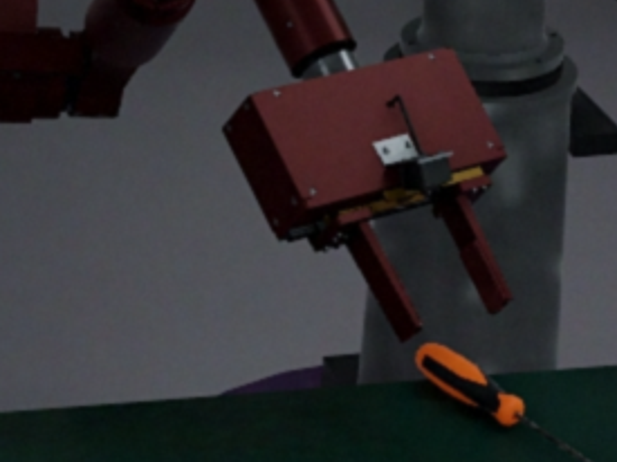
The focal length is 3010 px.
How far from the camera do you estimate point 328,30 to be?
1894 millimetres

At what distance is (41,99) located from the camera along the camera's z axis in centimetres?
223.4

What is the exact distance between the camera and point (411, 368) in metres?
2.512

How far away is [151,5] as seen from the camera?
2029 mm

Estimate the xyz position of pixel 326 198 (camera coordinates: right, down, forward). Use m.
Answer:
(0.011, -0.020, 1.831)

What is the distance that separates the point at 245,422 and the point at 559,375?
0.697 ft

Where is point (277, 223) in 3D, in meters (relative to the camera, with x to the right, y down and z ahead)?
(-0.019, -0.005, 1.850)

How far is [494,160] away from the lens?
1.907 meters

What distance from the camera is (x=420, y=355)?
1.882 metres

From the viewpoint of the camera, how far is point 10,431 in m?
1.808

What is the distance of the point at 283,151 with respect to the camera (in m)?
1.834

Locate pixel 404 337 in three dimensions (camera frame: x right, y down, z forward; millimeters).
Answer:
(59, 65, 1840)

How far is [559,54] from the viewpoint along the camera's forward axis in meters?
2.441
